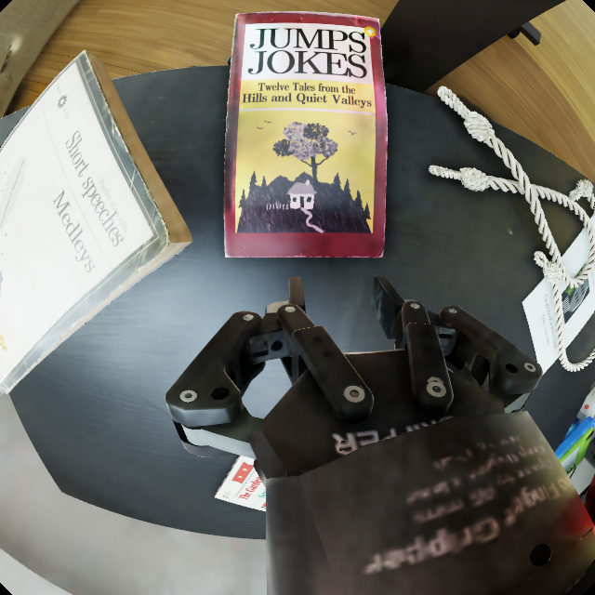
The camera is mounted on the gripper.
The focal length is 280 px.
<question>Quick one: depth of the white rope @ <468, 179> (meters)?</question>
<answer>0.17 m, roughly.</answer>
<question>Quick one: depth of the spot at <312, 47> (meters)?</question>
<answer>0.14 m, roughly.</answer>
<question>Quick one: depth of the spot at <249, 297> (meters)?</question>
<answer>0.20 m, roughly.</answer>
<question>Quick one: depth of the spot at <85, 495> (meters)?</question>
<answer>0.28 m, roughly.</answer>
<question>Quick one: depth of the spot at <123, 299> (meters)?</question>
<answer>0.20 m, roughly.</answer>
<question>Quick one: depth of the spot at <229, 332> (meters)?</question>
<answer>0.11 m, roughly.</answer>
